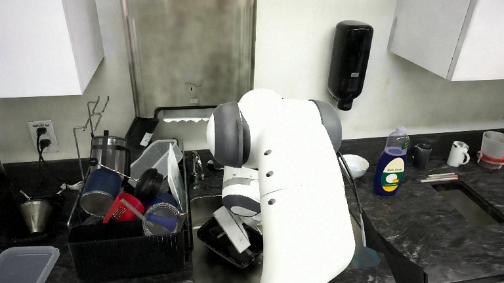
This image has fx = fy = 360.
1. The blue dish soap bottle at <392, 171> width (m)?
About 0.100 m, judging by the image.
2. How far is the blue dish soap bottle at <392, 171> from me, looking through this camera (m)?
It's roughly 1.206 m from the lens.
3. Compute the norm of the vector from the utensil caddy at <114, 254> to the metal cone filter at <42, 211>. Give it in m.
Just about 0.341 m.
